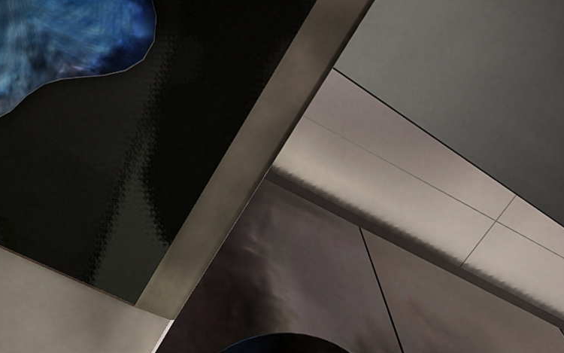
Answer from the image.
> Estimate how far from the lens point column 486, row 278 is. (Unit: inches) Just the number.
49.4
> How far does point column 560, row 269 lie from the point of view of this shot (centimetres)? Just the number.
125.7
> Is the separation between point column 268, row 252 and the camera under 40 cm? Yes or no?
no
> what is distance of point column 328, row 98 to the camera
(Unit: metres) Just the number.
1.095
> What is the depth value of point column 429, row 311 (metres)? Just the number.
0.947
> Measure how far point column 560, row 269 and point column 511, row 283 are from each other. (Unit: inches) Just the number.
3.5
